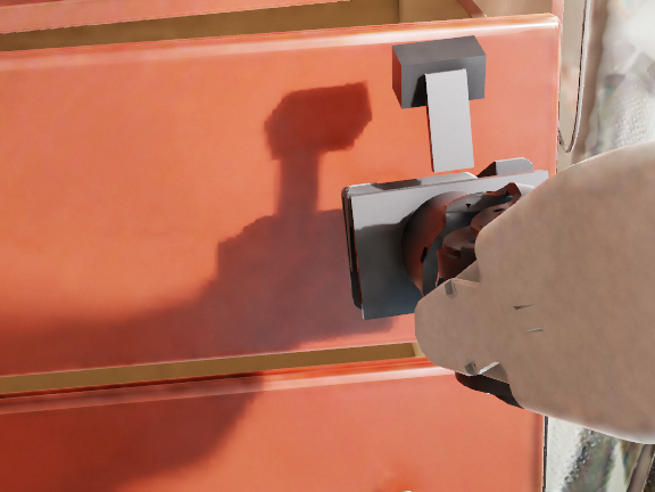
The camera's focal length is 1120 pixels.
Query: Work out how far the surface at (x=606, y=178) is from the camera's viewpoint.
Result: 0.335 m
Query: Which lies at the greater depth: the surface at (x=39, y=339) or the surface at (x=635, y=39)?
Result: the surface at (x=635, y=39)
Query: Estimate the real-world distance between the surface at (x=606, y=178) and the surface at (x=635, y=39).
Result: 0.648 m
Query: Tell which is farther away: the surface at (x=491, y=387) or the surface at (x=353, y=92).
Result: the surface at (x=353, y=92)
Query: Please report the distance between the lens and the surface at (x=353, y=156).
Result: 0.656 m
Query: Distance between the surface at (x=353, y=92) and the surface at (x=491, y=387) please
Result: 0.249 m
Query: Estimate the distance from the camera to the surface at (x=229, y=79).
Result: 0.627 m
